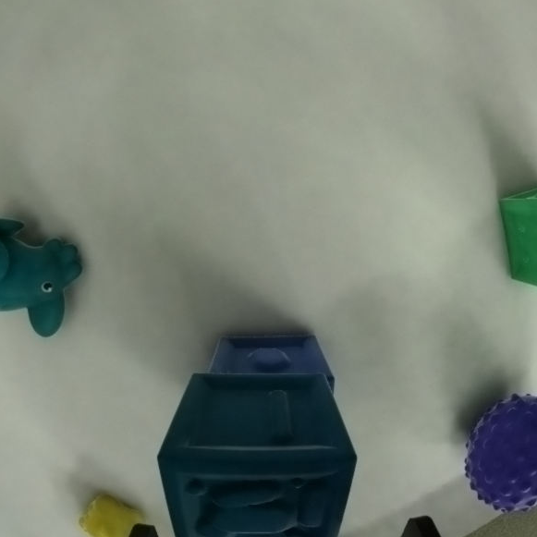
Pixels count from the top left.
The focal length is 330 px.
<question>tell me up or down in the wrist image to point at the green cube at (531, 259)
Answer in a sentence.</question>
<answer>Camera frame says up.</answer>
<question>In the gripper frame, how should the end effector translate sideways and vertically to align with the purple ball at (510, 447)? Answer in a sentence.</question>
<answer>To line the gripper up with the purple ball at (510, 447) in its own frame, it should move 14.1 centimetres right and 2.8 centimetres down.</answer>
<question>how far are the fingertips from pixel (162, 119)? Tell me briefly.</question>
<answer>About 19.2 centimetres straight-line.</answer>
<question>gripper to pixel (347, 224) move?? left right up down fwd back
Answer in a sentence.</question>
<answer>3.9 centimetres right, 9.3 centimetres up and 10.3 centimetres forward to get there.</answer>
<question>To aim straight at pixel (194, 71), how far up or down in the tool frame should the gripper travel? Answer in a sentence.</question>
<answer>Offset is 18.0 centimetres up.</answer>
